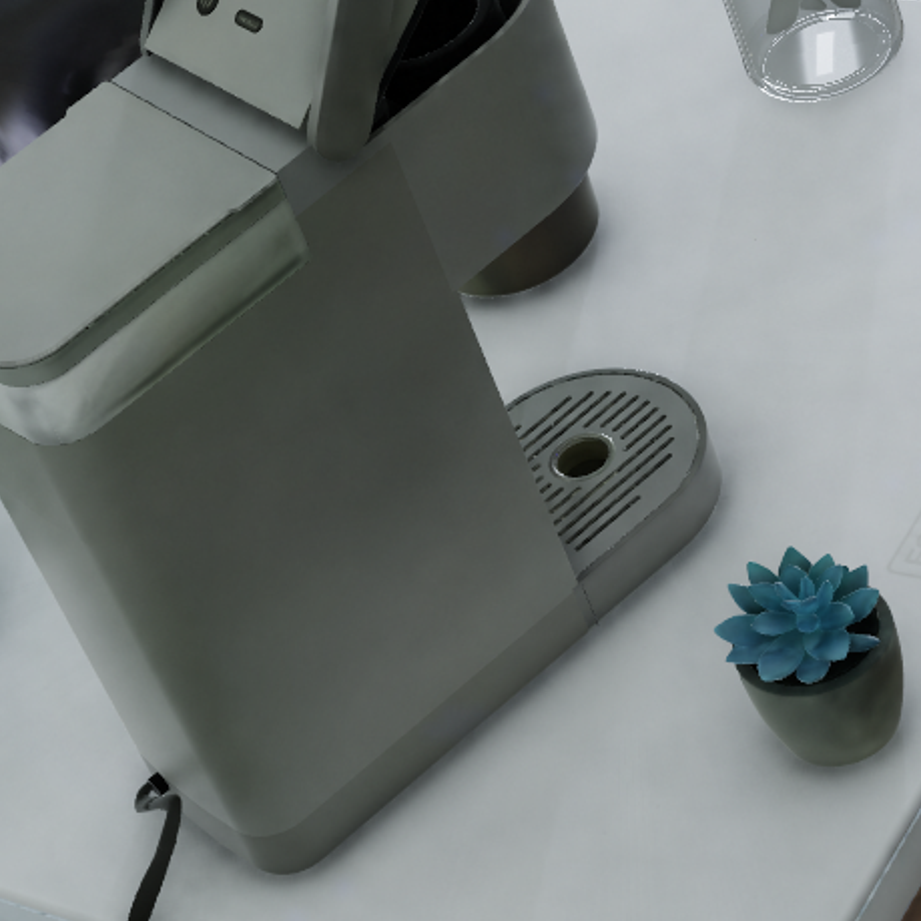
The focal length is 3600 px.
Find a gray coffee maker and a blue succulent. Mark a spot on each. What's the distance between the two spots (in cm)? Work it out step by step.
Gray coffee maker: pixel (199, 299), depth ≈ 129.2 cm
Blue succulent: pixel (831, 639), depth ≈ 133.7 cm
Offset in the image plane ≈ 26.7 cm
Depth offset = 133.7 − 129.2 = 4.5 cm
Straight-line distance = √(offset in the image plane² + depth offset²) = √(26.7² + 4.5²) = 27.1 cm
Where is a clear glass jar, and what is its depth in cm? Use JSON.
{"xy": [811, 35], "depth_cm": 162.9}
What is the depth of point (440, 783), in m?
1.456
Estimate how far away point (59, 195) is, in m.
1.327
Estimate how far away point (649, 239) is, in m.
1.639
